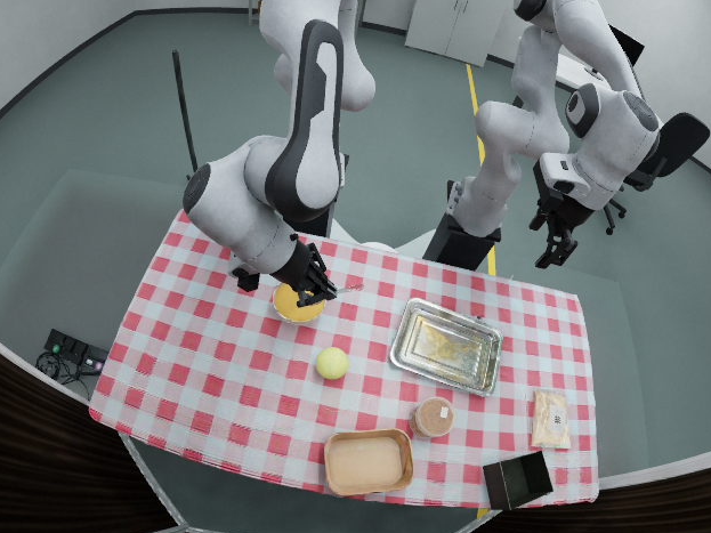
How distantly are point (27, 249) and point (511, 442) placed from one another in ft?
7.817

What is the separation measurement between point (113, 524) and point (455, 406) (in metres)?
0.882

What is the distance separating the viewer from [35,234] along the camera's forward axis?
149.2 cm

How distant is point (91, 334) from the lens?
50.68 inches

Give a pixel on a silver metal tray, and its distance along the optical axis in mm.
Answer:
(449,336), 820 mm

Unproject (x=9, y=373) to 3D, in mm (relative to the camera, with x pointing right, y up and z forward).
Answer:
(-825, -258, 543)

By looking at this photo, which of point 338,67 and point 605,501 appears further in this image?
point 605,501

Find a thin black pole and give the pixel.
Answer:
(180, 98)

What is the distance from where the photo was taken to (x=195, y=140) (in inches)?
80.94

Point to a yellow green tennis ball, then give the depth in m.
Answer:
(333, 356), 0.686 m

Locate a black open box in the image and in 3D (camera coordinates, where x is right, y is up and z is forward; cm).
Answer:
[522, 483], at (36.8, -48.2, 63.5)

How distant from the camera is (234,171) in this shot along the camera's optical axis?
1.463 ft

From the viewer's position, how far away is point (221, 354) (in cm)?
71.5

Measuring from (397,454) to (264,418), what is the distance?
27.7 cm

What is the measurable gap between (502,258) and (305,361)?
4.894 ft

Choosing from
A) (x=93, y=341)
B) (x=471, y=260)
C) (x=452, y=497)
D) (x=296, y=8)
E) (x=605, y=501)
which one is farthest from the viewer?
(x=93, y=341)

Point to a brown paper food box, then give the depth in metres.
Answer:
[385,451], 0.651 metres

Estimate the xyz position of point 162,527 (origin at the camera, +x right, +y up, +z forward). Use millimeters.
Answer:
(-600, -812, 792)

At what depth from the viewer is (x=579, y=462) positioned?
668 millimetres

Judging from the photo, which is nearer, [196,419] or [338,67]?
[338,67]

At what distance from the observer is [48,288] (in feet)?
4.428

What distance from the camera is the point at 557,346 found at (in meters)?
0.845
